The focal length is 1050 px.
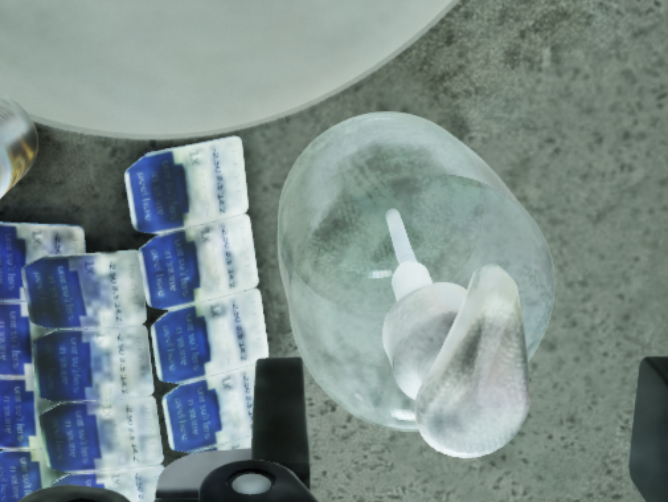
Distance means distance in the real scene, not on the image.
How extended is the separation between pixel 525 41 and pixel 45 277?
0.629 feet

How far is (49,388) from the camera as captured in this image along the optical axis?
1.267 feet

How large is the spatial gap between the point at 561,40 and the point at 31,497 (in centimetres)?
30.7

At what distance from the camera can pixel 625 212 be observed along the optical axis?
1.318 ft

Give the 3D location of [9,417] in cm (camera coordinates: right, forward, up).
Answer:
(-12.1, 39.1, -6.2)

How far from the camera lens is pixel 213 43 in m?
0.456

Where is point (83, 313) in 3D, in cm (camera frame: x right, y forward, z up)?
(-9.1, 38.0, -2.3)

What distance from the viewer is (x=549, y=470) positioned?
0.431m

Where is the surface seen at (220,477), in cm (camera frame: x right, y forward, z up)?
(-1.3, 12.1, -2.6)

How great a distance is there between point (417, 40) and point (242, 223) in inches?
3.58

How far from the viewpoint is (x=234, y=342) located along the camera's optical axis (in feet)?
1.289

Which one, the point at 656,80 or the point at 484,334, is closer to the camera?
the point at 484,334

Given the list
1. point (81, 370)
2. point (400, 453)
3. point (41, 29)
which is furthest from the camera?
point (41, 29)

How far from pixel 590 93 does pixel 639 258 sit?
0.068 meters

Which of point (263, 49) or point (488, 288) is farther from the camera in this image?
point (263, 49)

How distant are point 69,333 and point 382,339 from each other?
0.157 metres

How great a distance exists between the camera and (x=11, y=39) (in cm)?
44.8

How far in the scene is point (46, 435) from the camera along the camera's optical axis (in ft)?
1.281

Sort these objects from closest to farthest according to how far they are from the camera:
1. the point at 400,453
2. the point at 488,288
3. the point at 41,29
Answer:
the point at 488,288 < the point at 400,453 < the point at 41,29

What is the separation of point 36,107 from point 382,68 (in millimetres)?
137

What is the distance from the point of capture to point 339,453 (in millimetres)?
423

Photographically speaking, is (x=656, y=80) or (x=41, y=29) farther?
(x=41, y=29)

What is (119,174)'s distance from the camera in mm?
383
